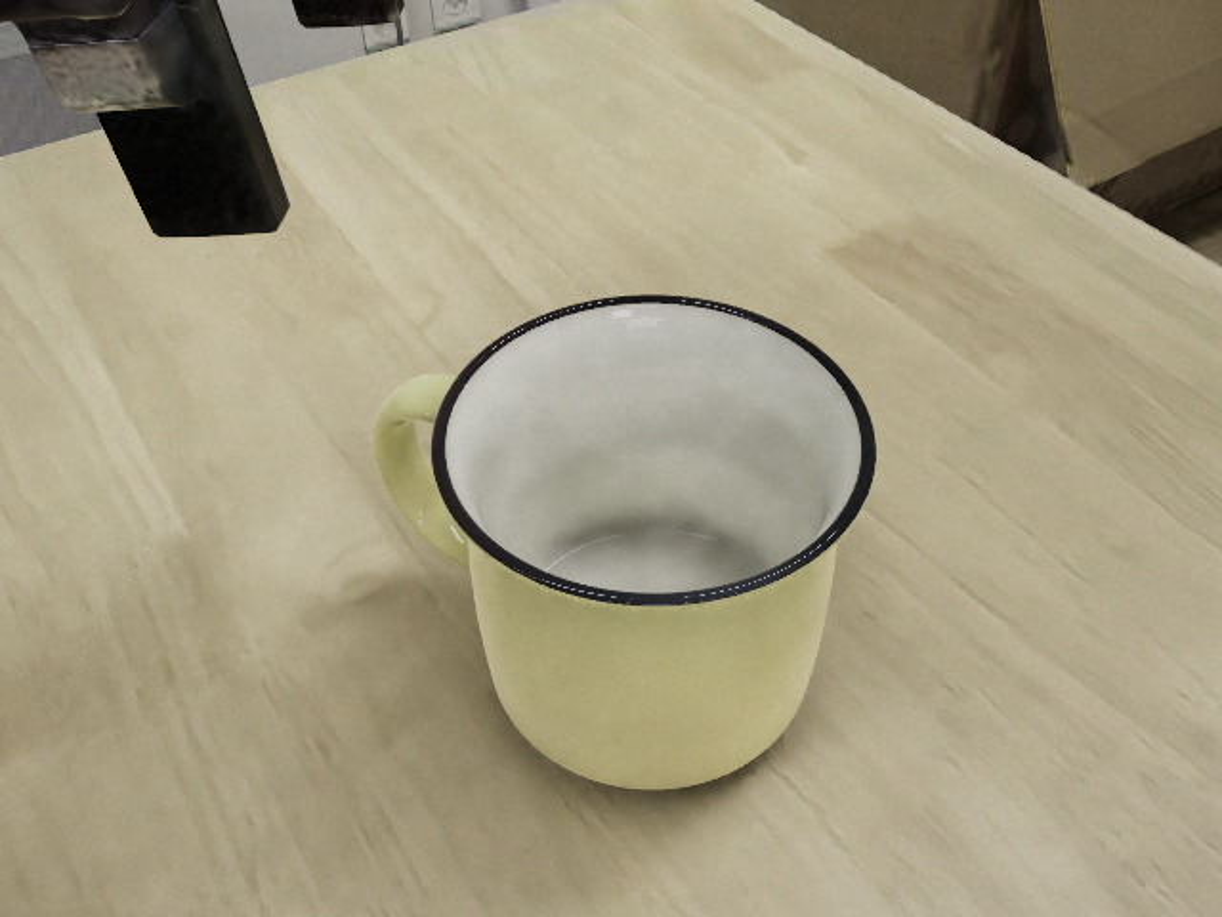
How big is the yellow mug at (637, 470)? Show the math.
Physical span ≈ 11.5 cm
Edge pixels: (552, 311), (780, 734)
Apparent span = √((780 - 552)² + (734 - 311)²) = 481 px
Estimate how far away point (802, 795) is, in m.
0.279
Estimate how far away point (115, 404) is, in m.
0.387
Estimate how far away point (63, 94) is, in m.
0.152
